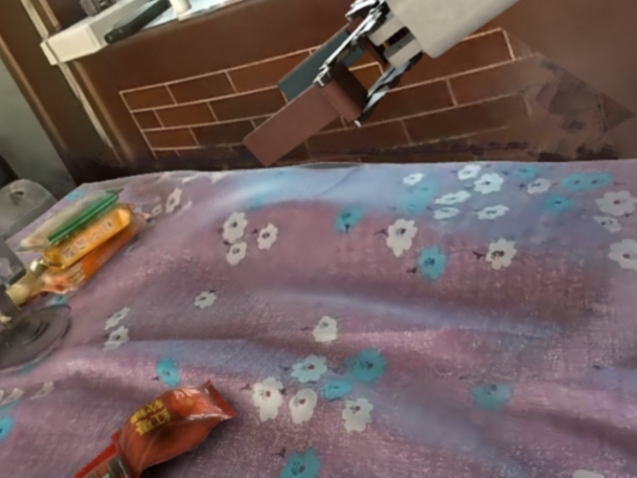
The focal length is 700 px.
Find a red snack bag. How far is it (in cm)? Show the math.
Position in the image: (175, 430)
Edges: (120, 456), (220, 394)
Span in pixels = √((220 − 120)² + (456 − 394)²) = 118 px
True span ≈ 6.9 cm
Distance from the camera = focal length × true span ÷ span in pixels = 700 × 6.9 ÷ 118 = 40.9 cm
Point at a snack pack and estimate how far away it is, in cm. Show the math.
Position in the image: (97, 260)
Edges: (45, 290), (147, 224)
Span in pixels = √((147 − 45)² + (290 − 224)²) = 121 px
True span ≈ 11.8 cm
Distance from the camera = focal length × true span ÷ span in pixels = 700 × 11.8 ÷ 121 = 68.3 cm
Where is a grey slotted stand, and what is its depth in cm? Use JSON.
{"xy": [33, 343], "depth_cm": 59.3}
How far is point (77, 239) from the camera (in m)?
0.660
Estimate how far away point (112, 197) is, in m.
0.692
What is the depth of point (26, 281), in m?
0.682
